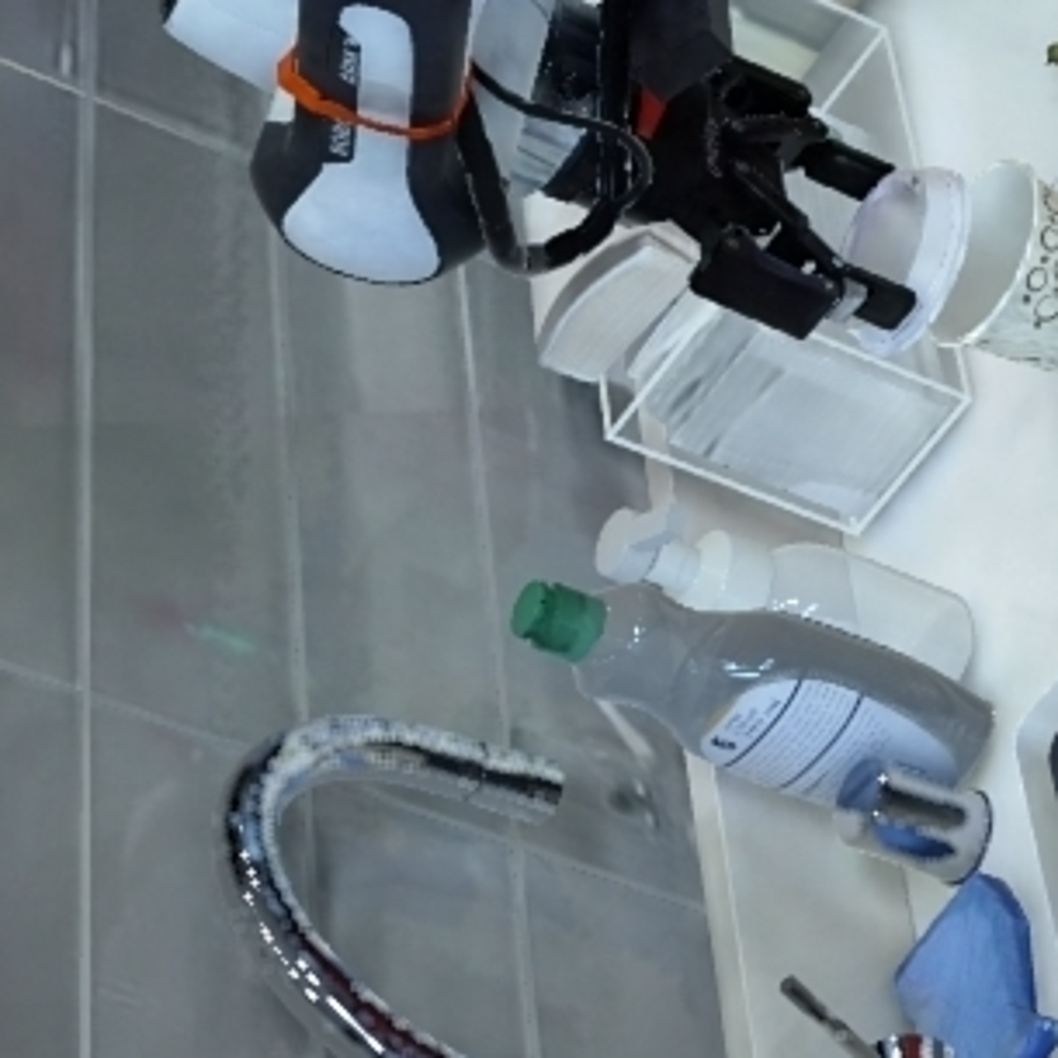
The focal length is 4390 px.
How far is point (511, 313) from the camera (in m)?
2.206
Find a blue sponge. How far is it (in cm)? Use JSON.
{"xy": [983, 955], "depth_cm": 191.1}
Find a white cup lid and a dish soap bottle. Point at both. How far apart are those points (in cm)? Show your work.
White cup lid: at (907, 206), depth ~ 192.7 cm
Dish soap bottle: at (868, 702), depth ~ 197.0 cm
Offset in the image plane ~ 22.2 cm
Depth offset = 197.0 - 192.7 = 4.3 cm
Distance = sqrt(offset in the image plane**2 + depth offset**2) = sqrt(22.2**2 + 4.3**2) = 22.6 cm
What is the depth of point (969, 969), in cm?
191.8
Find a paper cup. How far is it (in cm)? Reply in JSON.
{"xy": [1056, 251], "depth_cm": 190.7}
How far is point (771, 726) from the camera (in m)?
1.964
